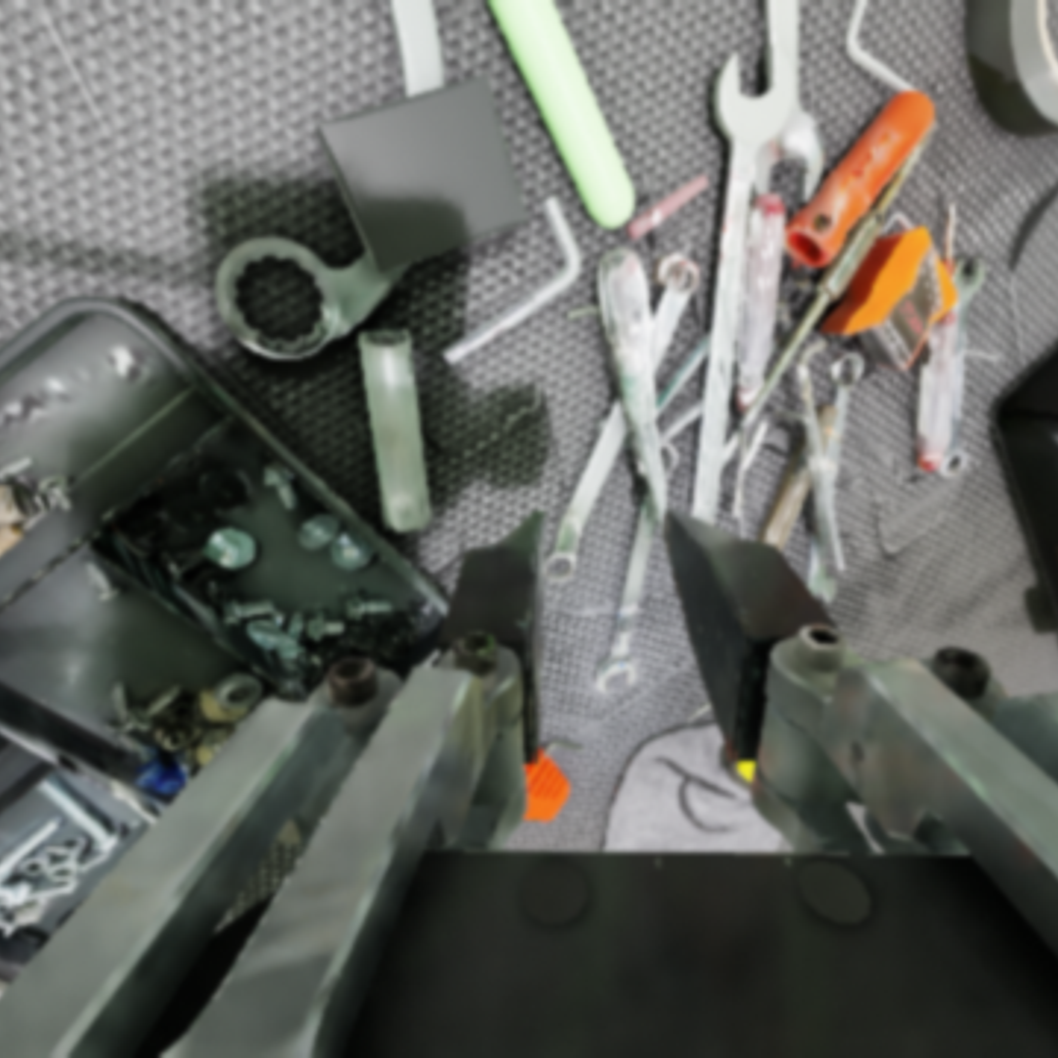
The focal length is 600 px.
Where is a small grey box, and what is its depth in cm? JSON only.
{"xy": [418, 186], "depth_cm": 19.1}
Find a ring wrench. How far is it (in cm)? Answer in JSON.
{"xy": [360, 295], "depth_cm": 20.6}
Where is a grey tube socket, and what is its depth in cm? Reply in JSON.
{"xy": [409, 509], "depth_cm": 22.9}
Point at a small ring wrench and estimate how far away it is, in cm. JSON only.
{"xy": [577, 501], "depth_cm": 26.2}
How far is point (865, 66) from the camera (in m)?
0.239
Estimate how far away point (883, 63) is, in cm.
24.4
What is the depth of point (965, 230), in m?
0.285
